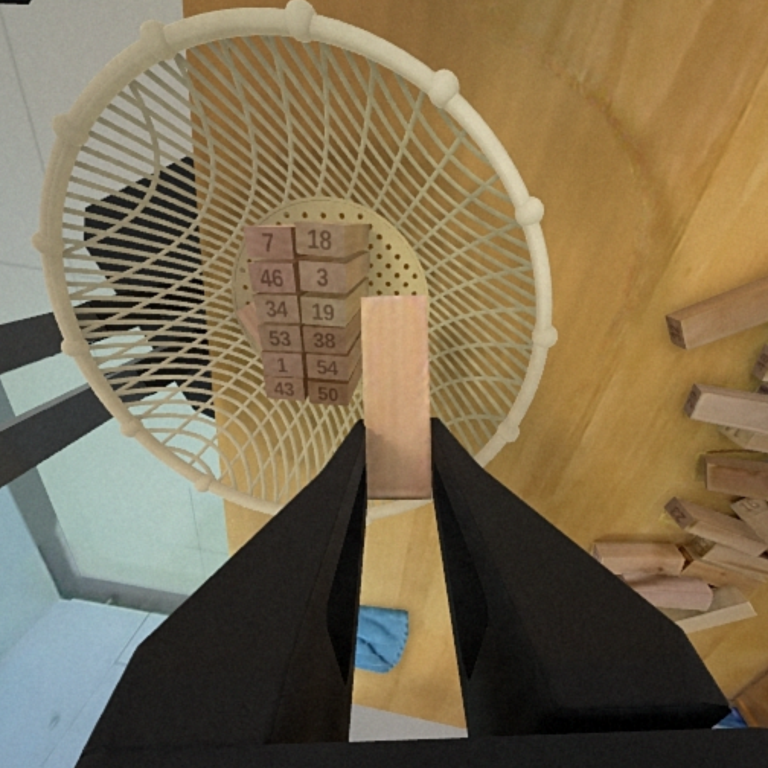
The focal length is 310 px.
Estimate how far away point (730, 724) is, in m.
0.339
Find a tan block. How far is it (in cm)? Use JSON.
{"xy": [398, 473], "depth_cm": 10.0}
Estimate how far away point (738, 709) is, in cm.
34.7
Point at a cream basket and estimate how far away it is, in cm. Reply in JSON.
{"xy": [75, 130], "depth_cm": 12.5}
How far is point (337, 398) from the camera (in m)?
0.165
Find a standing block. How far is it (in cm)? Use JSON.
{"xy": [323, 233], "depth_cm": 13.4}
